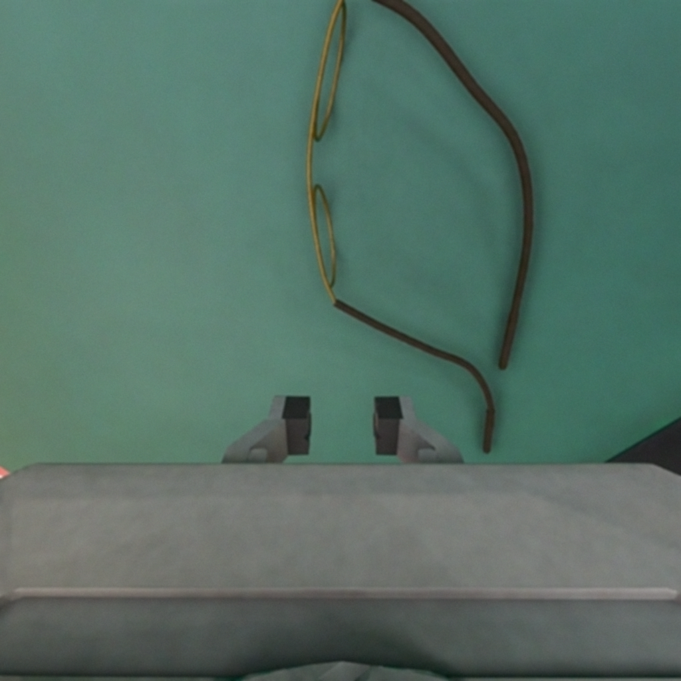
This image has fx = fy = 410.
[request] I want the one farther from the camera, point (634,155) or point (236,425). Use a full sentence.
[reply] From the camera's viewpoint, the farther of point (634,155) and point (236,425) is point (236,425).
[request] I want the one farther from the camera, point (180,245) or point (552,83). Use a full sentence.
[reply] From the camera's viewpoint, the farther of point (180,245) and point (552,83) is point (180,245).
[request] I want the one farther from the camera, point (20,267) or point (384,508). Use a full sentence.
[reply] From the camera's viewpoint, the farther of point (20,267) and point (384,508) is point (20,267).
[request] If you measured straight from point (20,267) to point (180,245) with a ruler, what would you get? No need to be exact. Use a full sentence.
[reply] The vector from point (20,267) to point (180,245) has a length of 11 centimeters.
